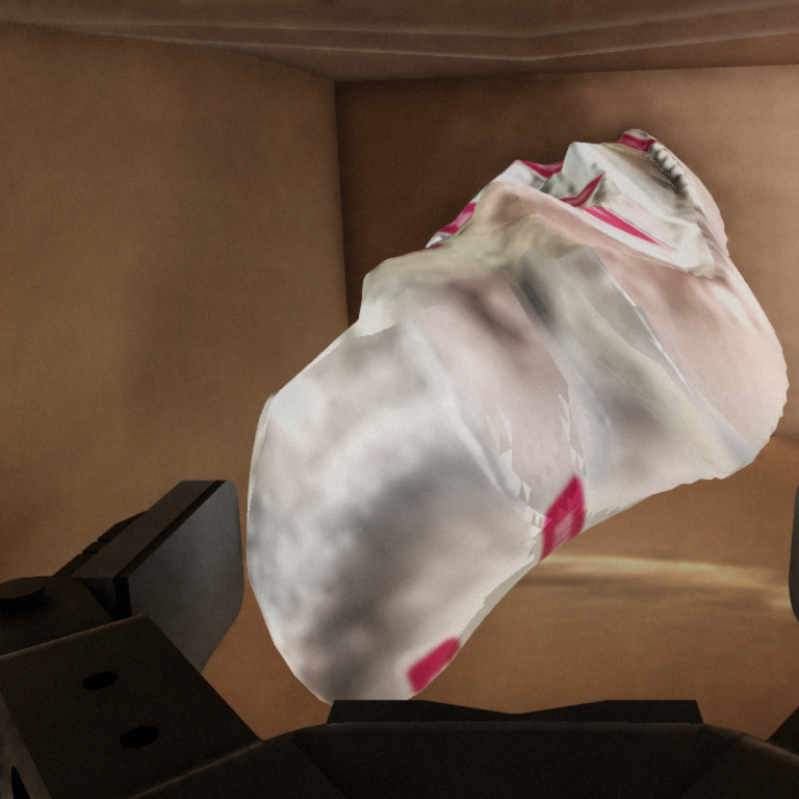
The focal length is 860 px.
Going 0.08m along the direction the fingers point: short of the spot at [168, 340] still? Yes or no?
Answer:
No.
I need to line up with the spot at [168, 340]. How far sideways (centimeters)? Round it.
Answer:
Left 7cm.
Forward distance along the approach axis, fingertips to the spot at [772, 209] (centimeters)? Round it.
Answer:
11cm.
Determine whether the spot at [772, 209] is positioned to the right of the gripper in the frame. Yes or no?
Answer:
Yes.
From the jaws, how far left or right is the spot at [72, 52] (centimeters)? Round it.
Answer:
Left 7cm.
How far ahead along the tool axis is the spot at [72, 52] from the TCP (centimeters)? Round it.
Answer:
2cm.
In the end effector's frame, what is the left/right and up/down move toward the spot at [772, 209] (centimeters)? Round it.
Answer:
Right 7cm, then up 5cm.
